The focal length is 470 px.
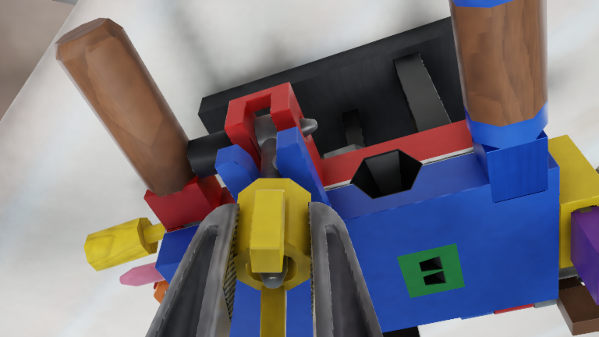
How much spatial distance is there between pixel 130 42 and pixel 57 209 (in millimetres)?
208

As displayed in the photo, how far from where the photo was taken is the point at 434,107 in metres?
0.180

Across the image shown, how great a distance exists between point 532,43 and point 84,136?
0.239 m

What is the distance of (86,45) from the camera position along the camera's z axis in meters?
0.125

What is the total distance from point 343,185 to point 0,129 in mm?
246

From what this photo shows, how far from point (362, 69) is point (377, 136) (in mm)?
40

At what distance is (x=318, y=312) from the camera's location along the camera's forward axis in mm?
90

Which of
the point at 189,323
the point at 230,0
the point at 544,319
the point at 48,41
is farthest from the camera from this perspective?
the point at 48,41

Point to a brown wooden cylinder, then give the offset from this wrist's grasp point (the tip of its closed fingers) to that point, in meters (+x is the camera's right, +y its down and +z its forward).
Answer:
(513, 79), offset (0.056, -0.034, -0.009)

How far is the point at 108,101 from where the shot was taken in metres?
0.134

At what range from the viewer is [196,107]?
253 millimetres

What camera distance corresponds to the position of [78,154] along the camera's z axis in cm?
27.6

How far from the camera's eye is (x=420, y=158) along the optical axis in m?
0.150

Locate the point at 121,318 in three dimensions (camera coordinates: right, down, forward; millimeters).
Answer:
(-143, 121, 379)

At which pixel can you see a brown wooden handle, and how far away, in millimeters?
(100, 58), 127 millimeters

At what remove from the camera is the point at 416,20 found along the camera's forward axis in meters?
0.223

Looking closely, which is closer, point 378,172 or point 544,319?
point 378,172

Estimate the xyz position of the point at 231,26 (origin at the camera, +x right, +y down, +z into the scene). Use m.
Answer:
(-0.033, -0.068, 0.225)

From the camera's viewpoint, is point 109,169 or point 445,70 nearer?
point 445,70
